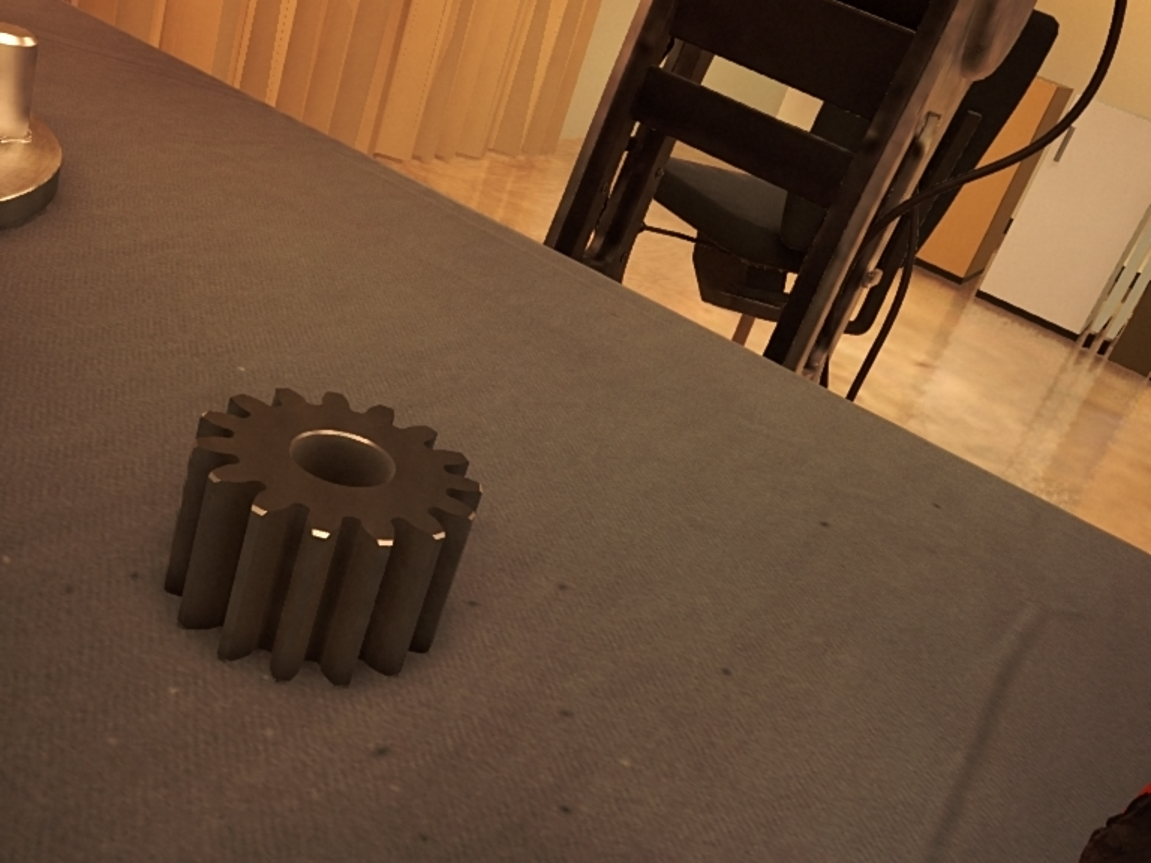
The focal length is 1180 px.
Width-wise, the gear comes in at 4.1 cm.
The gear lies at roughly 16.3 cm from the camera.
